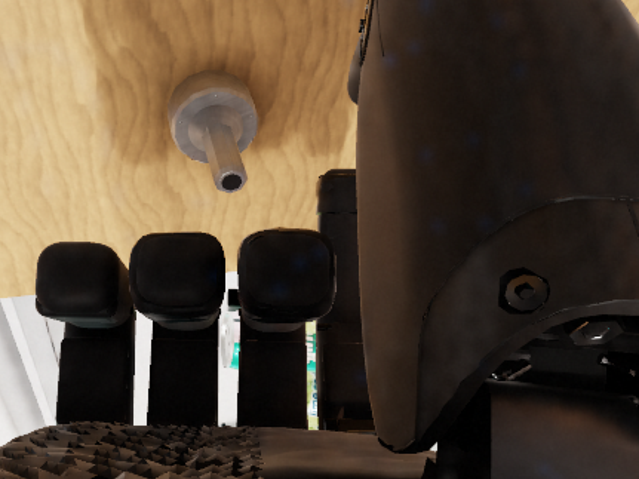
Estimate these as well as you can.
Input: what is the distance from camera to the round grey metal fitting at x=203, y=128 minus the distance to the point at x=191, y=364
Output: My estimate is 5.7 cm.
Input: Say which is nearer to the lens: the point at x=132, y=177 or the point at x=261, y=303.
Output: It looks like the point at x=261, y=303 is nearer.
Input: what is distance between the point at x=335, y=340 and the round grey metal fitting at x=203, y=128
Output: The distance is about 8.1 cm.
